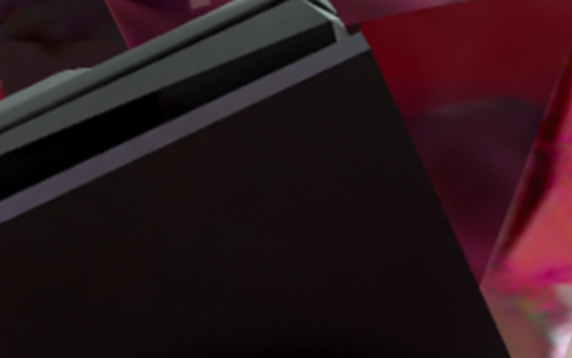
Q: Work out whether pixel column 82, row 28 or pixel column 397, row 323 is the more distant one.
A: pixel column 82, row 28
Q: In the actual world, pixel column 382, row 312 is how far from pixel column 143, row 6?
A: 0.364m
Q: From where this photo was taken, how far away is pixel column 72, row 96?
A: 0.483m
